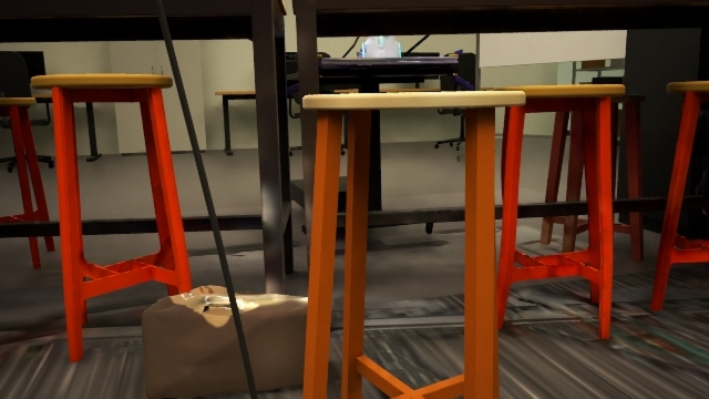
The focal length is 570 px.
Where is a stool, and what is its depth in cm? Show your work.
Position in the image: (544, 100)
Edges: (502, 211), (612, 211)
Span in pixels = 612 - 502 = 110 px
Real span: about 26.7 cm
Depth = focal length * real span / span in pixels = 570 * 26.7 / 110 = 138.4 cm
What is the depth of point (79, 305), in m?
1.395
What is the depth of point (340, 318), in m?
1.644
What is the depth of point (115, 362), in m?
1.391
